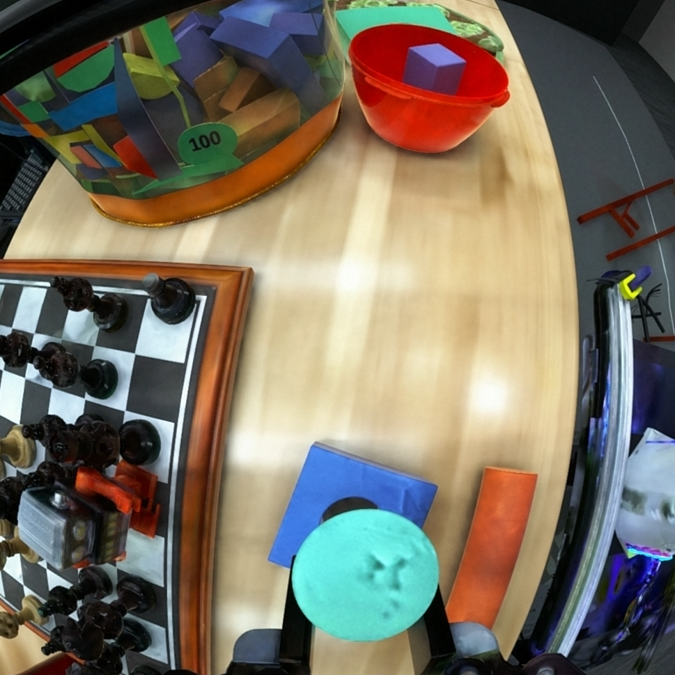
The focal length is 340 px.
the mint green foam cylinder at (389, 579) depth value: 66 mm
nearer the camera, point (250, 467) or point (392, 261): point (250, 467)
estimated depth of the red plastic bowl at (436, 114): 203 mm
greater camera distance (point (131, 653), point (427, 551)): point (131, 653)
